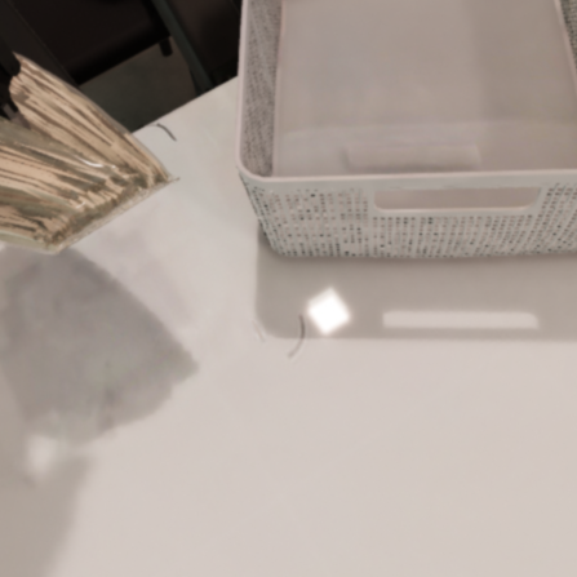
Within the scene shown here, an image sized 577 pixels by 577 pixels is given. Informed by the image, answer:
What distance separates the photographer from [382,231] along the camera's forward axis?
57.0 centimetres

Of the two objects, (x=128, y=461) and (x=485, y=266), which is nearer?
(x=128, y=461)

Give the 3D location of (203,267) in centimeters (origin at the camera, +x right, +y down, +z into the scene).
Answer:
(-7.2, -1.8, 63.3)

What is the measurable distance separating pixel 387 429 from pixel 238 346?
128 mm

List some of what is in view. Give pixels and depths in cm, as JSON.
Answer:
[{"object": "grey container", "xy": [424, 70], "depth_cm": 69.9}]

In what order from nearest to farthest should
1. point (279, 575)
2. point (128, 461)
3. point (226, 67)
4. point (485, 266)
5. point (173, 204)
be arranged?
point (279, 575) < point (128, 461) < point (485, 266) < point (173, 204) < point (226, 67)

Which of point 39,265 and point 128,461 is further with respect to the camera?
point 39,265

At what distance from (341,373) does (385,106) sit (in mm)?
253

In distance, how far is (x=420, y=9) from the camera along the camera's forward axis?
0.733 meters

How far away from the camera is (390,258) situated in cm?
62.3

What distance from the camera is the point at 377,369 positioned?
1.914 feet

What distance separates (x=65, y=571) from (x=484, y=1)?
0.615 metres

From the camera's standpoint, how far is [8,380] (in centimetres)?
60.4

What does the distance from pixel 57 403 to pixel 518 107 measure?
0.461 metres

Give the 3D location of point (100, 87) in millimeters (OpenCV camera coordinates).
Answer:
(-443, -474, 1732)

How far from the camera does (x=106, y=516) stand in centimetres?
55.1

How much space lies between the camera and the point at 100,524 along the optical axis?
0.549m

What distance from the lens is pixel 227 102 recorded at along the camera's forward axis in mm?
709
